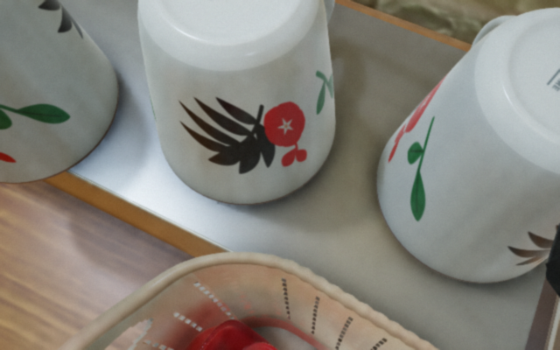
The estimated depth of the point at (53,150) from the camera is 8 inches.
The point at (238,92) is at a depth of 6 inches.
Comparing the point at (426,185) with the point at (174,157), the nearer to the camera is the point at (426,185).
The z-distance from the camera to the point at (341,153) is 9 inches.
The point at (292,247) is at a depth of 8 inches.
